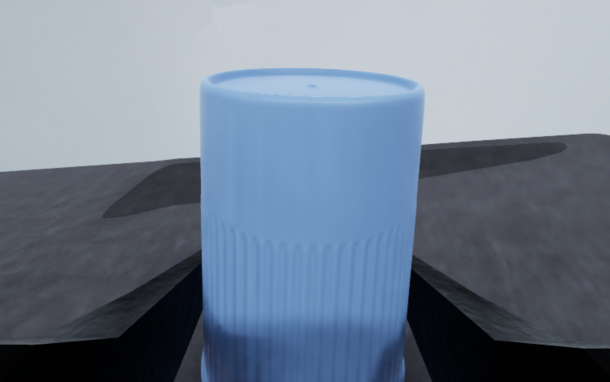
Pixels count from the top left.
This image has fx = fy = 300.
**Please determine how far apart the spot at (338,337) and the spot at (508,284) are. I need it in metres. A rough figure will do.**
0.21 metres

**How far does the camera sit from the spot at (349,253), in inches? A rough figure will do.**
3 inches

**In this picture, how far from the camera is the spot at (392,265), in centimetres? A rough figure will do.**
8 centimetres

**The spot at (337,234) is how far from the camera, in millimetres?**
67 millimetres

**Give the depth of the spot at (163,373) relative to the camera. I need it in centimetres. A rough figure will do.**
9 centimetres

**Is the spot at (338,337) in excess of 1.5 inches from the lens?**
yes

